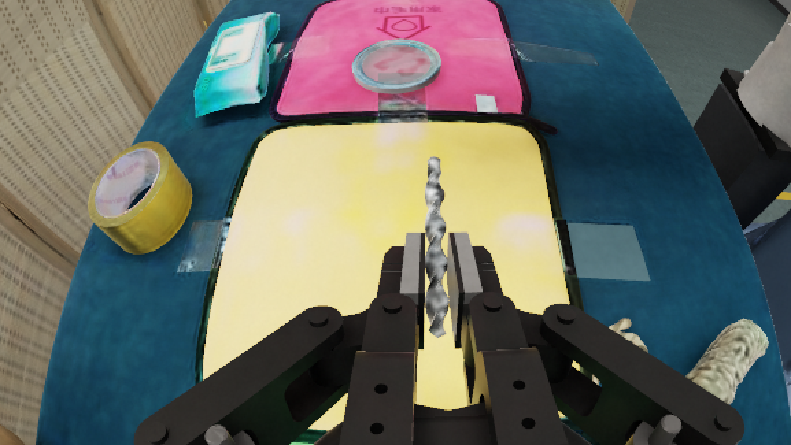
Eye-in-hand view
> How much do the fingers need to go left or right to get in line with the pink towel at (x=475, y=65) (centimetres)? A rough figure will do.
6 to the right
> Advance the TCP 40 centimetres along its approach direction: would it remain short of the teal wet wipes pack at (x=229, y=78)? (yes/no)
No
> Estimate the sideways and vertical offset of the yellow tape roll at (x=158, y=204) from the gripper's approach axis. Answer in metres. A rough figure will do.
0.23 to the left, 0.04 down
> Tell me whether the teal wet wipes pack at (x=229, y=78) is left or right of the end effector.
left
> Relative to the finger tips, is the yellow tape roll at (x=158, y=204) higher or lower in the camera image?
Higher
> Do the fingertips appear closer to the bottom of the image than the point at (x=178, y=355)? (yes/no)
No
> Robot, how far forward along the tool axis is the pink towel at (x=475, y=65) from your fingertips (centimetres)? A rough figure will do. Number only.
36
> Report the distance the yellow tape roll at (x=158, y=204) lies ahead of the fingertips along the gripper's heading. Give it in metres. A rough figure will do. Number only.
0.15
